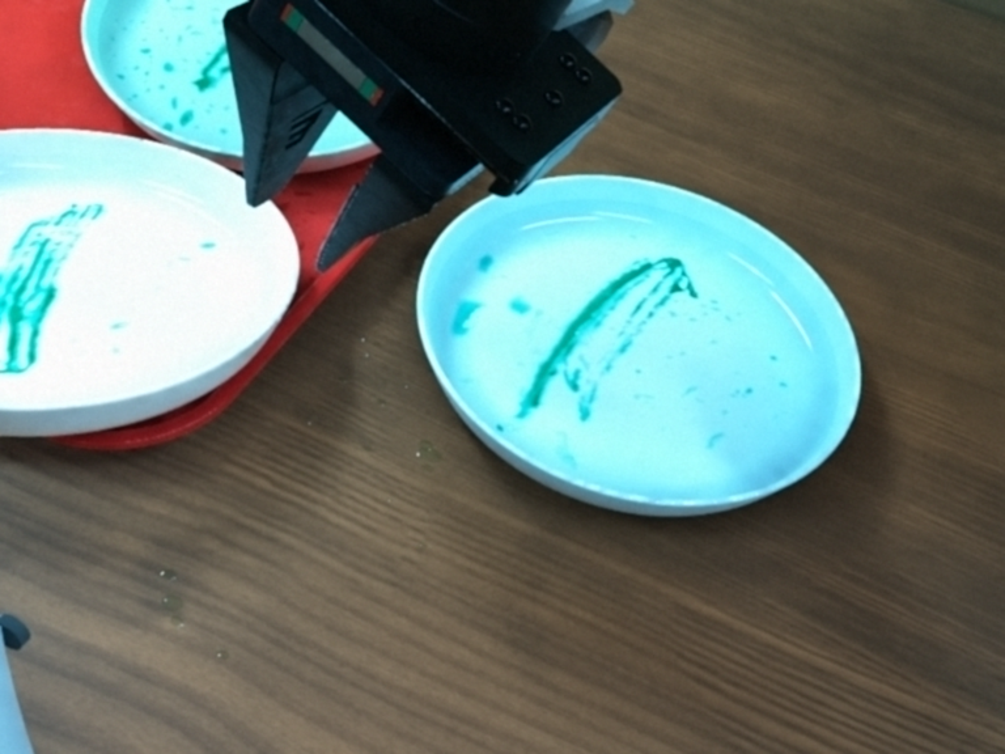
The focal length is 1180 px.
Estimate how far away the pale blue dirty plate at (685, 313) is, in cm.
48.2
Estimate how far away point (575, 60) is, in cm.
33.3
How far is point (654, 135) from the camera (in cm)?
61.8
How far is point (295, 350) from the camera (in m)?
0.481
